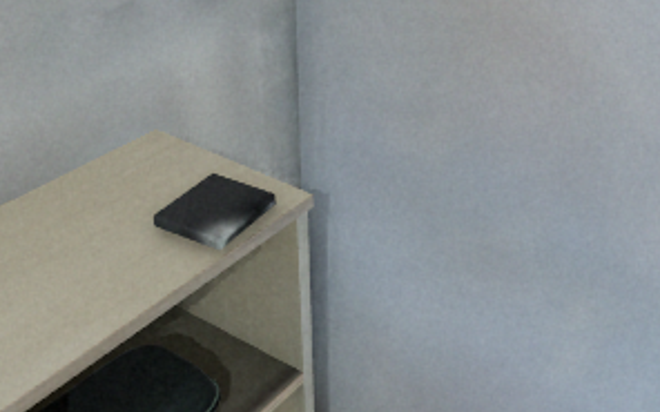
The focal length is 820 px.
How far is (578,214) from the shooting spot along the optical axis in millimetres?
1141

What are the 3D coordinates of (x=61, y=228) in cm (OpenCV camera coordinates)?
(-27.9, 2.5, 89.7)

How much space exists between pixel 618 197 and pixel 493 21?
29.1cm

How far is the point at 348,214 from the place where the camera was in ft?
4.694

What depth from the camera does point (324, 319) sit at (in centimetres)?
160.6

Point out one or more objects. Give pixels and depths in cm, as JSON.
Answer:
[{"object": "small black flat box", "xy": [221, 214], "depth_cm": 88.8}]

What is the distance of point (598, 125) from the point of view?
1063 mm

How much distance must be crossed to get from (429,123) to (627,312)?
0.409m

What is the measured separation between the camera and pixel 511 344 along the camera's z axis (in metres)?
1.330

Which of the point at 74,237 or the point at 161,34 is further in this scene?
the point at 161,34

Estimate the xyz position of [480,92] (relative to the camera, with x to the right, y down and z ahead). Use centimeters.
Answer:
(21.4, -16.0, 115.5)

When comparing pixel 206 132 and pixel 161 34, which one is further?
pixel 206 132

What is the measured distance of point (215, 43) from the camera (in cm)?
118.0

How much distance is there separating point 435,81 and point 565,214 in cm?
26.9

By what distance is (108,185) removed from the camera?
3.169ft

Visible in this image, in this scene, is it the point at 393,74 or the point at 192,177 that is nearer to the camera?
the point at 192,177

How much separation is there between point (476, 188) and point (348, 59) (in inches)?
10.90

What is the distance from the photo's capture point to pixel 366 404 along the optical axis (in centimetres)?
164.9
